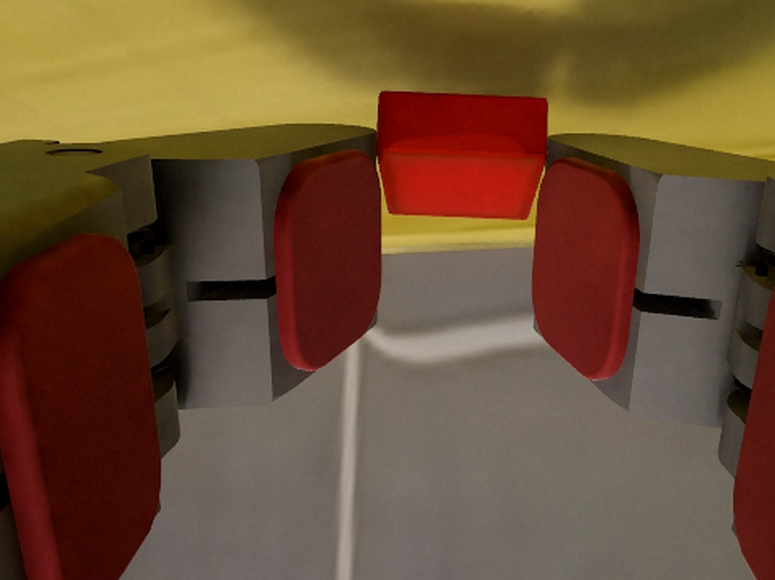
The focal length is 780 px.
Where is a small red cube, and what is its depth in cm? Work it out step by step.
Position in the image: (470, 134)
Opposite edges: (376, 152), (546, 159)
Span in the image = sqrt((546 - 376)^2 + (159 - 152)^2) = 170 px
Real span ≈ 2.8 cm
Distance = focal length * real span / span in the image = 780 * 2.8 / 170 = 12.8 cm
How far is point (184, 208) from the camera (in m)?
0.10
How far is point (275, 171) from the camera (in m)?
0.10
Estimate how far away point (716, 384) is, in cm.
10.6
